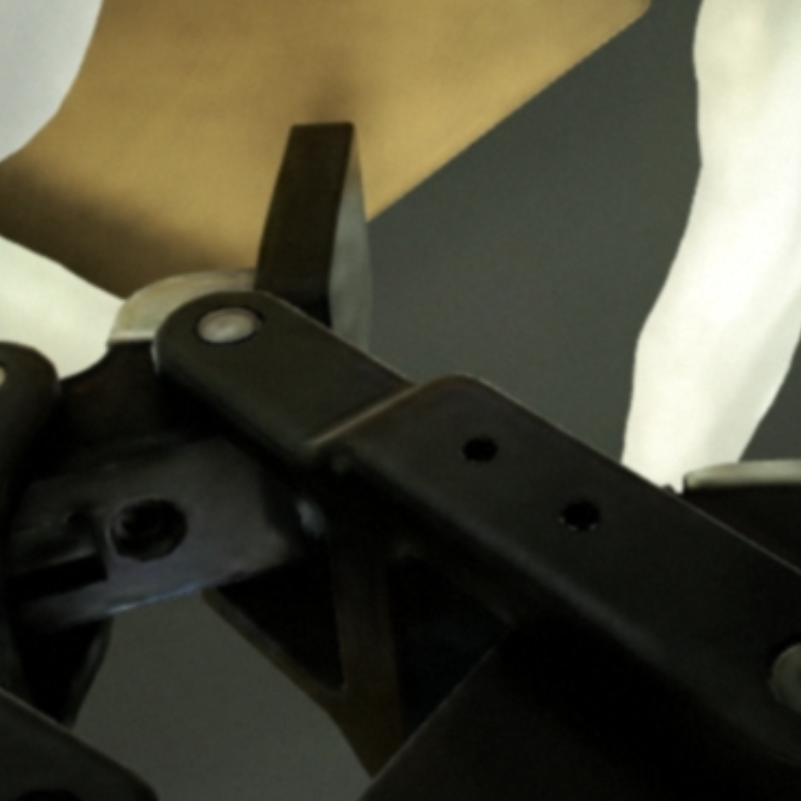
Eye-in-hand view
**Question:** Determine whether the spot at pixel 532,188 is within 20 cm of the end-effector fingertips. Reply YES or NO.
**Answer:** NO.

